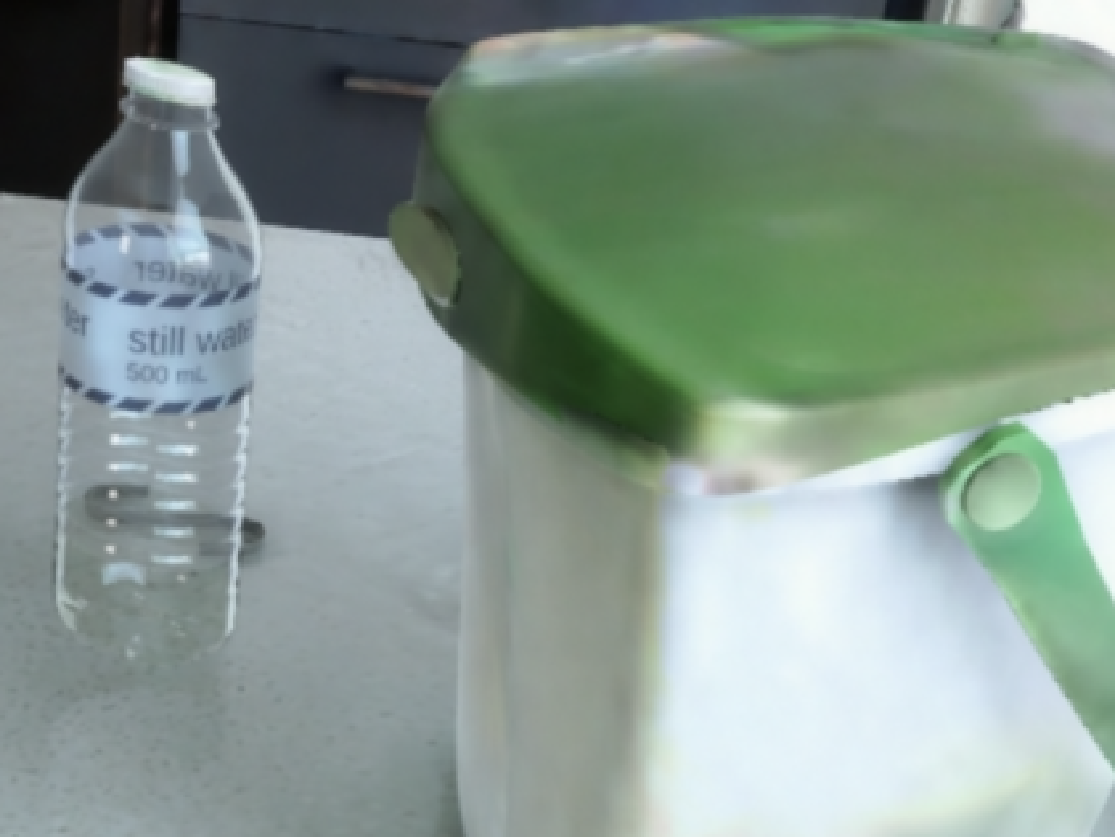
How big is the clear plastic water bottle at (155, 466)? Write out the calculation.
Physical size ≈ 18.6 cm
Opposite edges: (151, 666), (165, 100)
Size in pixels = sqrt((165 - 151)^2 + (666 - 100)^2) = 566 px
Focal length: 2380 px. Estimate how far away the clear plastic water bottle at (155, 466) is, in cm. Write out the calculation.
Depth = focal length * physical size / size in pixels = 2380 * 18.6 / 566 = 78.2 cm
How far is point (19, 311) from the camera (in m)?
1.06
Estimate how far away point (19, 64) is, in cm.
219.9
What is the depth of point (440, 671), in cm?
82.7
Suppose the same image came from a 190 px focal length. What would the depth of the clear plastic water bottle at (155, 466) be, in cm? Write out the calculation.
Depth = focal length * physical size / size in pixels = 190 * 18.6 / 566 = 6.2 cm
